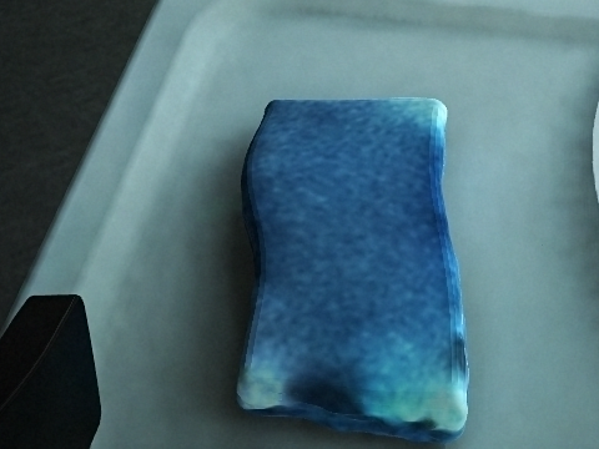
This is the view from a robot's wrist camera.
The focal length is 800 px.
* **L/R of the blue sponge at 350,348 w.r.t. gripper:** left
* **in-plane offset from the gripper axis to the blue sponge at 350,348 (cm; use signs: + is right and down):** (-1.1, 5.0)
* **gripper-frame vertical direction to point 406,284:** down
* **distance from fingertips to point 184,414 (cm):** 12.1
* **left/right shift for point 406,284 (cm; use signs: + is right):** 0.5
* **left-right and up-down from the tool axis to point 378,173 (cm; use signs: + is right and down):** (-0.3, 1.8)
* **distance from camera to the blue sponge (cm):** 21.2
